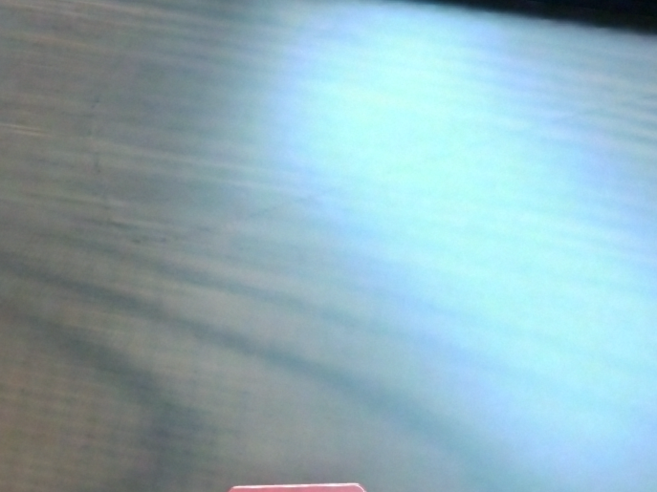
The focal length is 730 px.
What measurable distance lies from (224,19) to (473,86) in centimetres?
8.6

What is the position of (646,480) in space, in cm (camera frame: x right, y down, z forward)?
(7.8, 5.8, 18.9)

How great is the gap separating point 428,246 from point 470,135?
40 millimetres

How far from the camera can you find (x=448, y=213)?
0.715 feet

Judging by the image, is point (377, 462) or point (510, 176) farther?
point (510, 176)

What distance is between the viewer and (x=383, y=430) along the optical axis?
192 mm

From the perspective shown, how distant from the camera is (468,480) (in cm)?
18.8

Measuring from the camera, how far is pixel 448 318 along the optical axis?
0.672ft

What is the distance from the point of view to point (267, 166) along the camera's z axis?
22.3cm

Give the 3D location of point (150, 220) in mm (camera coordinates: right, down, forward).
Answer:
(-53, -8, 214)

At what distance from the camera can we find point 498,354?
201 millimetres

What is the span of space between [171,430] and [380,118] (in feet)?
0.369

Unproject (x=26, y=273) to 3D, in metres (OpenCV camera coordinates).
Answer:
(-0.087, 0.008, 0.206)

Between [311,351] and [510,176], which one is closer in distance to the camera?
[311,351]

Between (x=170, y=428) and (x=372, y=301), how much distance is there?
0.211 feet

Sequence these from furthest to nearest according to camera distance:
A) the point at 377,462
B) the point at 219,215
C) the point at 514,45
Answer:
the point at 514,45 > the point at 219,215 > the point at 377,462

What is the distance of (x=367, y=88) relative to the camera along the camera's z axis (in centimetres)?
23.5

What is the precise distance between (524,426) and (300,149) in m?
0.101

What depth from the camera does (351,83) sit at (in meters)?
0.236

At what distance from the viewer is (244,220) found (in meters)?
0.215

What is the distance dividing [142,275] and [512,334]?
10.4 cm

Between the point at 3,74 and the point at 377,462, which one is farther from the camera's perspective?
the point at 3,74

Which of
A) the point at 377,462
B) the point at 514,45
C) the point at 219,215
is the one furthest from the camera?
the point at 514,45
